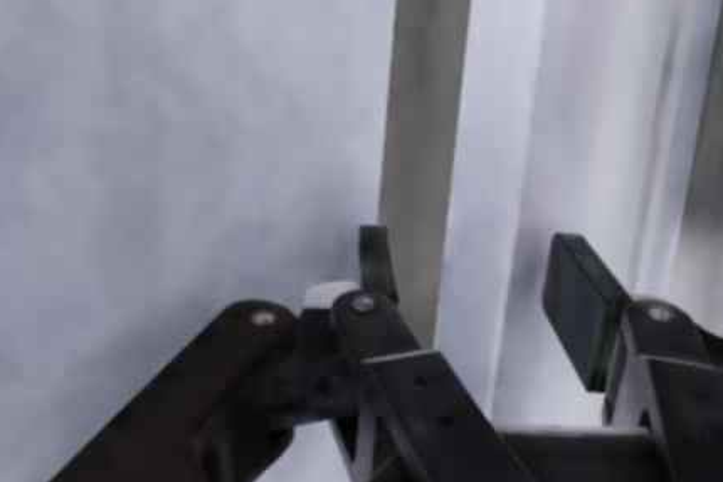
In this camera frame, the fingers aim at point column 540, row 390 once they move down.
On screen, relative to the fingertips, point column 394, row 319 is lower.
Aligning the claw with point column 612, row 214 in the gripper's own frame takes 6.4 cm right and 1.4 cm down.
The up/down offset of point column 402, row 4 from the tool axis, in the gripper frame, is 5.1 cm up.
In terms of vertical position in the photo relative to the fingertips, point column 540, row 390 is further down.
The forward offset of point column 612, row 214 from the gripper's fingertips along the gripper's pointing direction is 6.4 cm.
